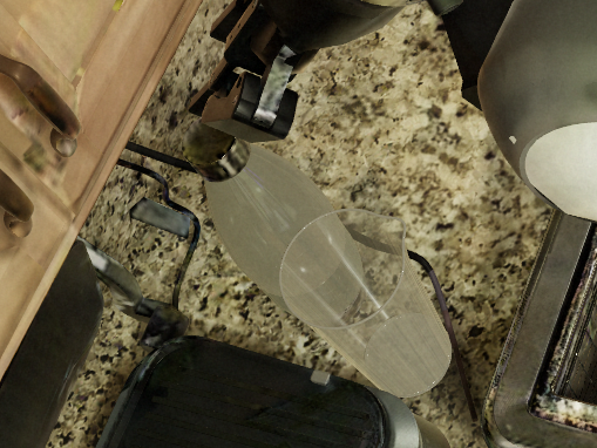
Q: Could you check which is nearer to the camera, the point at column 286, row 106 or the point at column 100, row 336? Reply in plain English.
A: I'd say the point at column 286, row 106.
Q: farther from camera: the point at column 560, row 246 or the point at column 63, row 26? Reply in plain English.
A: the point at column 560, row 246
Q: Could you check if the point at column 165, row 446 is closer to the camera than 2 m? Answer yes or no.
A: yes
